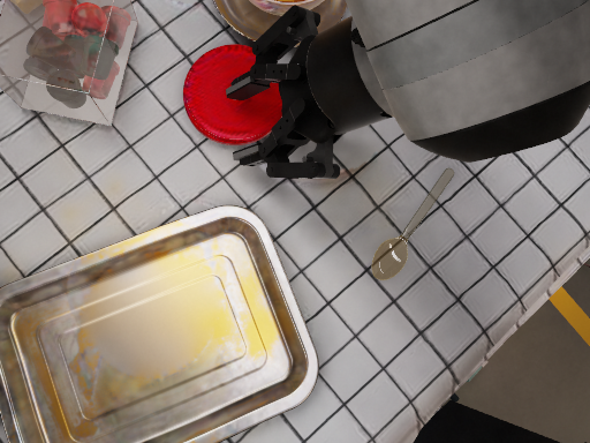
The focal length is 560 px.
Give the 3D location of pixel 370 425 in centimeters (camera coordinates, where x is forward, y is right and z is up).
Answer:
(49.5, 6.7, -18.0)

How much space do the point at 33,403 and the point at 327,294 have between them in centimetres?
26.8

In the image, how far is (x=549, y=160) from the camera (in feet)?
1.820

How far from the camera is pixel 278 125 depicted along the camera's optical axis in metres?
0.438

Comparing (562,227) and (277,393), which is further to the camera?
(562,227)

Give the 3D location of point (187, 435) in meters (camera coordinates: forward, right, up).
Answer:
(0.466, -0.090, -0.179)

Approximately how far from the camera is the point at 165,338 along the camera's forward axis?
48.9 cm

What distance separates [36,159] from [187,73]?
0.524ft

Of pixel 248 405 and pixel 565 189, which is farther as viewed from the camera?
pixel 565 189

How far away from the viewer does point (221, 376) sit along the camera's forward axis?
1.601ft

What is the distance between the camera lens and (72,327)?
483 mm

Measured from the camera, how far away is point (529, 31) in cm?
20.7

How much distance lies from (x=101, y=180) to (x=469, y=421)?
0.518 m

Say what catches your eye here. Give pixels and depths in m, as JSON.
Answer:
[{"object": "spoon", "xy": [392, 260], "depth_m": 0.522}]

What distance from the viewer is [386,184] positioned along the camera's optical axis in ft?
1.752

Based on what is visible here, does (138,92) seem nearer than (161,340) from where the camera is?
No

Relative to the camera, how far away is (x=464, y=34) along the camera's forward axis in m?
0.210

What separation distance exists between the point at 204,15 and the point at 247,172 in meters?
0.164
